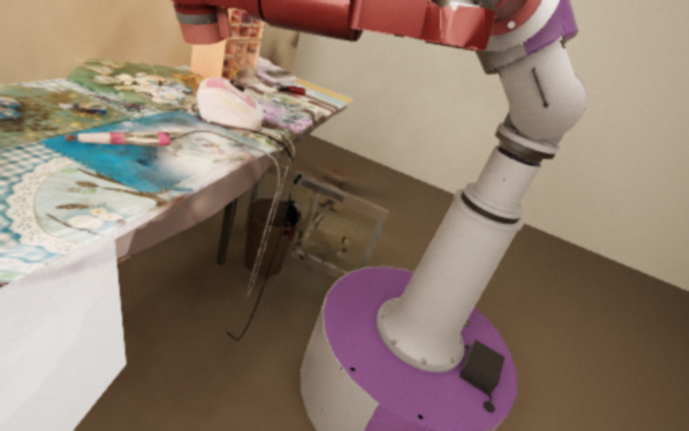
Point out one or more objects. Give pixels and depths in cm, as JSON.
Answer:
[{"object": "blue board", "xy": [155, 164], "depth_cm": 61.0}, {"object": "pink rotary drill handpiece", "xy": [124, 139], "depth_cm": 62.2}]

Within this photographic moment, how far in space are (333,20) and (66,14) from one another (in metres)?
0.888

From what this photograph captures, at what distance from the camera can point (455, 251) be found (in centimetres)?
86.4

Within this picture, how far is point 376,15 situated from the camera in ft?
1.503

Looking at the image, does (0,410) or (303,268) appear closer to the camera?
(0,410)

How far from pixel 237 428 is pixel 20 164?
2.684 feet

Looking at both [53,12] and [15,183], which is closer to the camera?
[15,183]

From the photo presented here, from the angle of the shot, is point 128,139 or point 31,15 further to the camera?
point 31,15

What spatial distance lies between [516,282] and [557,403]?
0.744 m

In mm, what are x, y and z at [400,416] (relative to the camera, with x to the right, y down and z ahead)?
(121, 435, 835)

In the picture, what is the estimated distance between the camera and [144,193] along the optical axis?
543mm

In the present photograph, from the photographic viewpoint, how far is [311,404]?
3.365 feet

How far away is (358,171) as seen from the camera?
2.732m

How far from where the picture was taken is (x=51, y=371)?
428 mm

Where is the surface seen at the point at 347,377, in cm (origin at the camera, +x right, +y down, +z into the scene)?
(0.8, 37.2, 88.6)

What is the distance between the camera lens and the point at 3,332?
0.361 metres

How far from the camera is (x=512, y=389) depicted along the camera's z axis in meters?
0.995

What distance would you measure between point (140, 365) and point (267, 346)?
36.5cm
